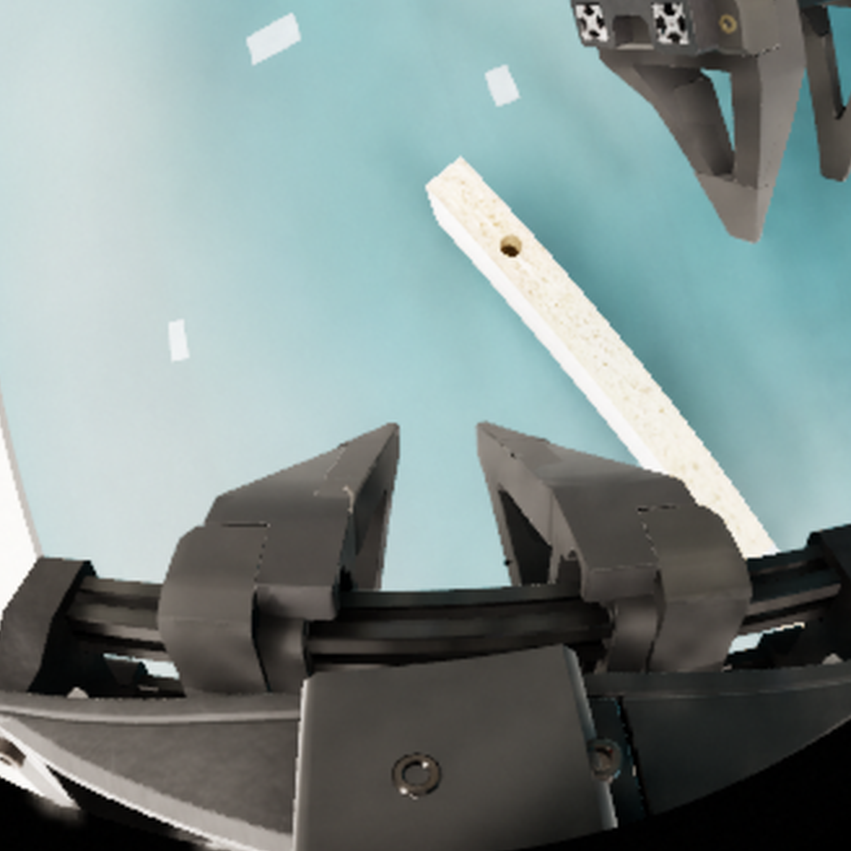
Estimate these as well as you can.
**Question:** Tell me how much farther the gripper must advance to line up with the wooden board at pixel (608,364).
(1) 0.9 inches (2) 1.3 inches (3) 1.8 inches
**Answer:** 2

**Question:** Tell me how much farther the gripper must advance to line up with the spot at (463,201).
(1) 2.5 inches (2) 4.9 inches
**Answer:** 1

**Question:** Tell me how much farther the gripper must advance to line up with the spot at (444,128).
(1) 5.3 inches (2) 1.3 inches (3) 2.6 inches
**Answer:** 1

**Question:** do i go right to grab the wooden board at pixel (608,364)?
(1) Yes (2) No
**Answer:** 1

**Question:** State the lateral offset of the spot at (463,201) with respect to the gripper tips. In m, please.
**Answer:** right by 0.011 meters

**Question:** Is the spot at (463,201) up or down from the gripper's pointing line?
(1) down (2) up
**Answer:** 2

